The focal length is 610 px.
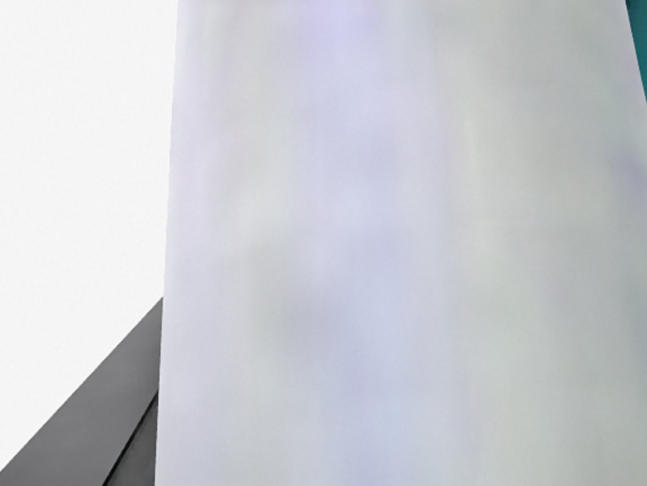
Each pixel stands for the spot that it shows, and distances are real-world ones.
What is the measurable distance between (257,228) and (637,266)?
0.016 meters

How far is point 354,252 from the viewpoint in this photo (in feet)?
0.076

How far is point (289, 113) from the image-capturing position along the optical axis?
1.03 inches

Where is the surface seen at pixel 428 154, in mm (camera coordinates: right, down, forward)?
(4, -3, 24)

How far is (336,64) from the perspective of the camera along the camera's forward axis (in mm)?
26

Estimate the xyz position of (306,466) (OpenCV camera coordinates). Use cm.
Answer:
(-0.1, 0.8, 2.2)

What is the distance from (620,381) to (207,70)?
0.023m

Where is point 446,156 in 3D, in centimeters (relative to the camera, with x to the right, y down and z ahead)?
(0.5, -0.3, 2.4)

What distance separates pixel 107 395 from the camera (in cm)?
4.7

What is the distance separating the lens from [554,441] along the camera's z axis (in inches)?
0.81

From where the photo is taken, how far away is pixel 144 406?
4.5 cm

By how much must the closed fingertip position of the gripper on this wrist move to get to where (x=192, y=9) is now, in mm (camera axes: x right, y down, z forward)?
(-13, -23, -37)

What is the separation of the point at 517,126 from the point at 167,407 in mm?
19

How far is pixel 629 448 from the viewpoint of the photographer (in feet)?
0.068

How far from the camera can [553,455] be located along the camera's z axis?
0.020 meters

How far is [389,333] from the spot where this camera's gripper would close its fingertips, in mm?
49

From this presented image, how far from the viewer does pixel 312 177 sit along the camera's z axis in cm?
2.5
